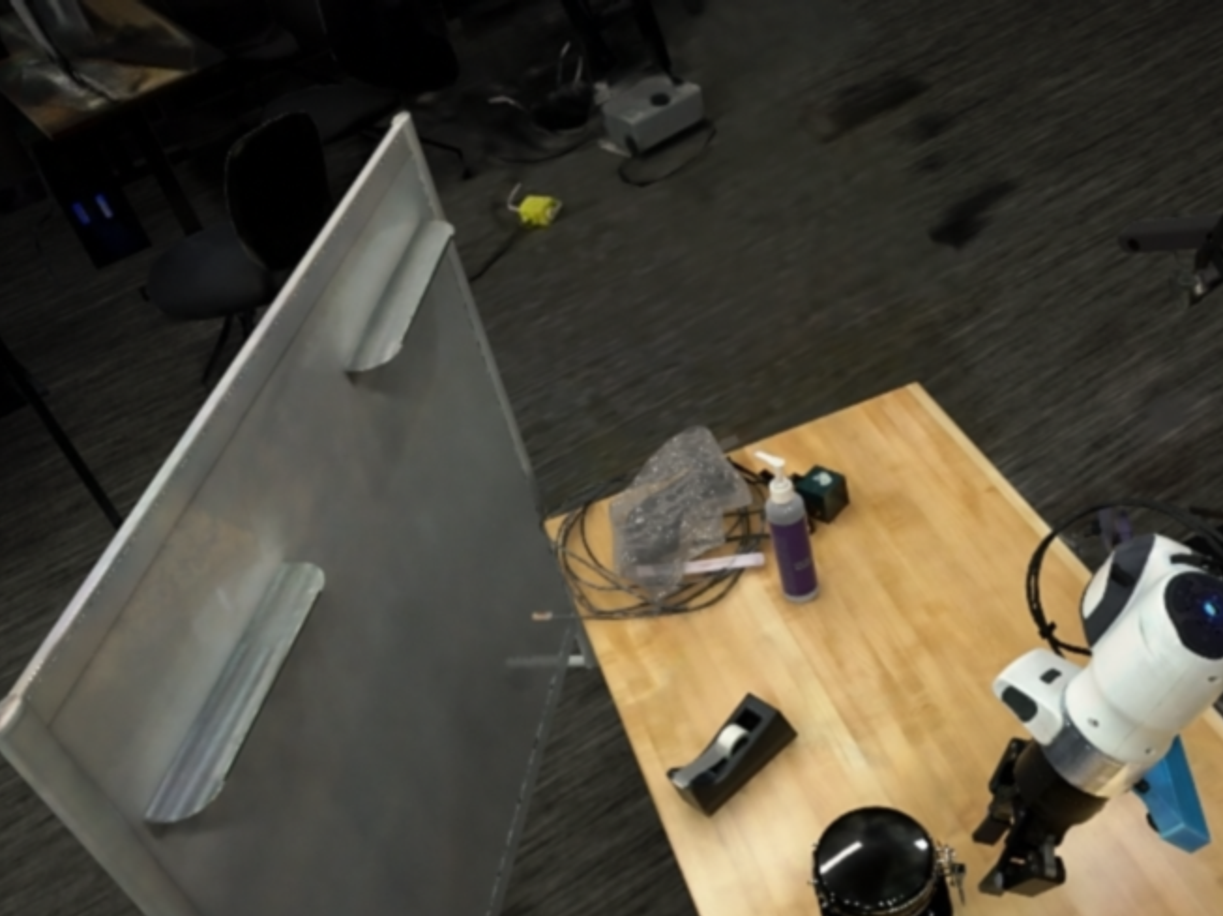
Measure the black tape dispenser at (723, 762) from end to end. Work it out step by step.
True size ≈ 14.3 cm
Endpoints: (684, 801), (777, 710)
Size in pixels = √((777 - 684)² + (801 - 710)²) = 130 px
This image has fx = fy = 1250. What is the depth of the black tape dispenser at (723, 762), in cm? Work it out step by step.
Distance = focal length · true size / size in pixels = 1250 · 14.3 / 130 = 137.5 cm
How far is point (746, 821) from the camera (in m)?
1.355
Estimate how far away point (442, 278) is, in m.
2.051
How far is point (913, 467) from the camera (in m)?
1.731
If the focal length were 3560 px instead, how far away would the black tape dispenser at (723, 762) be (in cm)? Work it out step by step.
Distance = focal length · true size / size in pixels = 3560 · 14.3 / 130 = 391.6 cm
